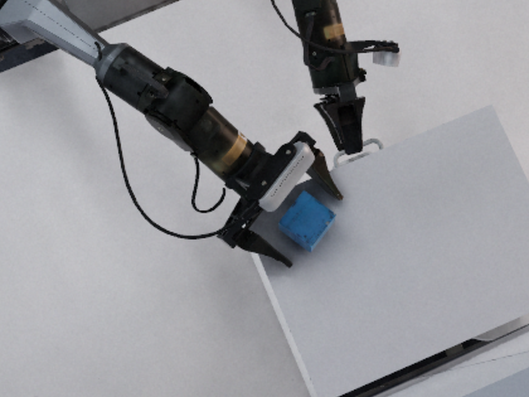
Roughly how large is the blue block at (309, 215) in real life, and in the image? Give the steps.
Real size: about 5.6 cm
Opposite edges: (293, 239), (320, 202)
Size in pixels = sqrt((320 - 293)^2 + (239 - 202)^2) = 46 px
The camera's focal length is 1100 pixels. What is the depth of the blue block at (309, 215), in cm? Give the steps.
Distance from the camera = focal length * real size / size in pixels = 1100 * 5.6 / 46 = 133.9 cm
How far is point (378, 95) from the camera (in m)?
1.761
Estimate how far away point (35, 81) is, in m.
1.746
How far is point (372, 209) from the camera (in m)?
1.374
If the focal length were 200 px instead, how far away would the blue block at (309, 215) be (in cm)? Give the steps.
Distance from the camera = focal length * real size / size in pixels = 200 * 5.6 / 46 = 24.3 cm
